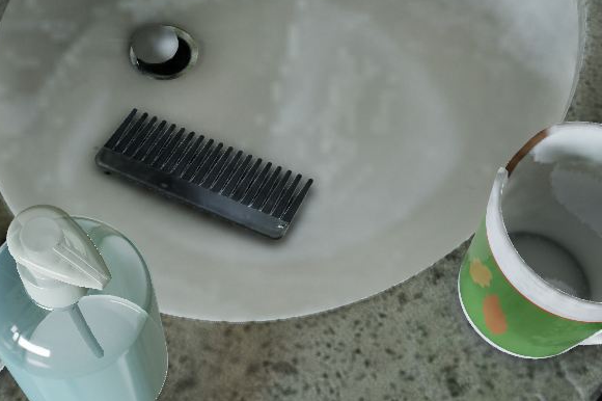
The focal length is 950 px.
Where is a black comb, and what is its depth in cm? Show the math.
Position in the image: (204, 196)
Edge pixels: (112, 134), (296, 211)
Apparent size = √((296 - 112)² + (211 - 134)²) = 199 px
Actual size ≈ 15.1 cm
Distance from the camera = focal length · actual size / apparent size = 950 · 15.1 / 199 = 72.1 cm
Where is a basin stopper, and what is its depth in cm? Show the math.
Position in the image: (157, 46)
Edge pixels: (132, 45), (178, 45)
Apparent size = 178 - 132 = 46 px
Actual size ≈ 3.6 cm
Distance from the camera = focal length · actual size / apparent size = 950 · 3.6 / 46 = 74.3 cm
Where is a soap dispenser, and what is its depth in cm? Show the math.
Position in the image: (87, 375)
Edge pixels: (6, 366), (149, 268)
Apparent size = √((149 - 6)² + (366 - 268)²) = 173 px
Actual size ≈ 6.9 cm
Distance from the camera = focal length · actual size / apparent size = 950 · 6.9 / 173 = 37.9 cm
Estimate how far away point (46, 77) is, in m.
0.700
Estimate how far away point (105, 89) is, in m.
0.733
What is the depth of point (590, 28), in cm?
60.1
